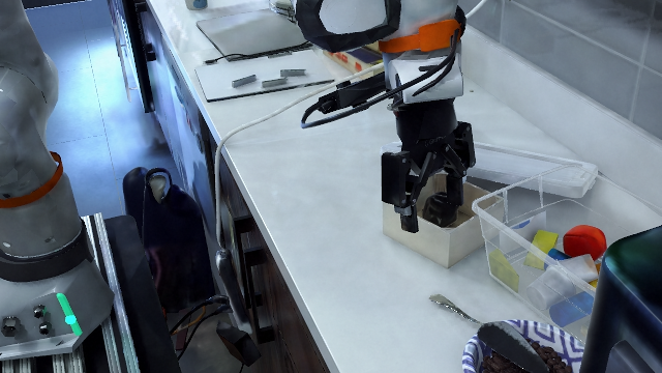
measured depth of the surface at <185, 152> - 2.3 m
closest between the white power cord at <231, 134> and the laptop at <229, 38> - the white power cord
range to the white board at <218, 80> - 1.7 m
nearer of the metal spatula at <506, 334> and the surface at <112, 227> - the metal spatula at <506, 334>
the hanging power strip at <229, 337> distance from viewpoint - 1.6 m
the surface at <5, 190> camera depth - 0.9 m
